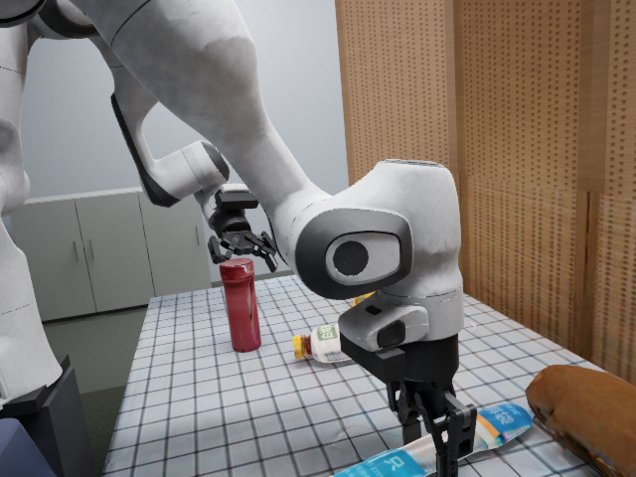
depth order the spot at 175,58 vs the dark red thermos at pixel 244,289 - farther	the dark red thermos at pixel 244,289
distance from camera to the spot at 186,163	99.5 centimetres
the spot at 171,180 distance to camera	99.1 centimetres
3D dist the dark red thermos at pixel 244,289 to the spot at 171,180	30.6 centimetres
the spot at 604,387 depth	51.1 centimetres
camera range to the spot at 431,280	46.1 centimetres
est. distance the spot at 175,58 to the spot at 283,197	20.2 centimetres
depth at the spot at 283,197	53.2 centimetres
